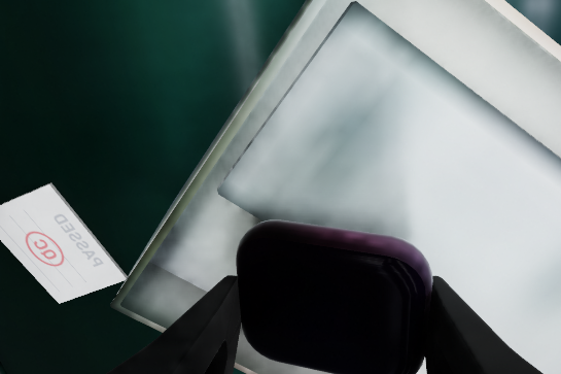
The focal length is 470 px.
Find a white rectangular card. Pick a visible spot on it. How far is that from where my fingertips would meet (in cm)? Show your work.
Where the fingertips would meet: at (331, 295), depth ≈ 11.5 cm
White rectangular card: at (69, 259), depth ≈ 17.5 cm
Ahead = object depth - fingertip depth = 17.5 - 11.5 = 6.0 cm
Right of the fingertips ≈ -9.8 cm
Down from the fingertips ≈ 0.6 cm
Total distance = sqrt(ahead^2 + right^2 + down^2) = sqrt(6.0^2 + (-9.8)^2 + 0.6^2) = 11.5 cm
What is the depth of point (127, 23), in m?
0.137
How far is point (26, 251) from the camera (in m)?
0.174
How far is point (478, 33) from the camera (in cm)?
10.4
